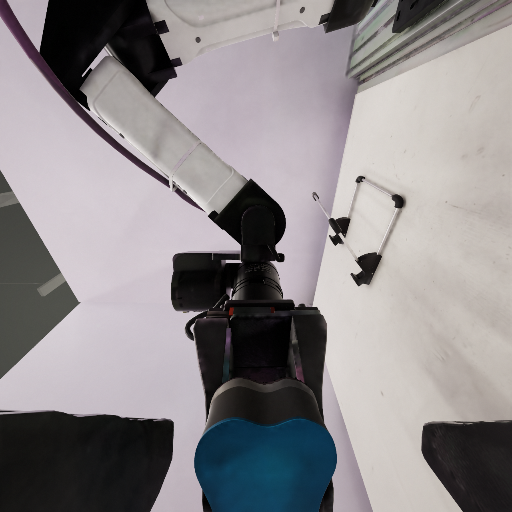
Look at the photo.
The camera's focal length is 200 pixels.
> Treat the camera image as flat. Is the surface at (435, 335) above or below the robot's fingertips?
Above
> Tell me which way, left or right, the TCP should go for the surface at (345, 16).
Right
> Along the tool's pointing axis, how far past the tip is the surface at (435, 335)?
~18.5 cm
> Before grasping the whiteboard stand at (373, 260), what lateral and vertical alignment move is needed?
20.1 cm to the right and 3.3 cm up
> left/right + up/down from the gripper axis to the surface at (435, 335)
21.5 cm to the right and 5.6 cm down
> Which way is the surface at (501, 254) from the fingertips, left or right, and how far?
21.7 cm to the right
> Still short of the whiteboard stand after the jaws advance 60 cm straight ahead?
No
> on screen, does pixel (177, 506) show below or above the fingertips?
Below
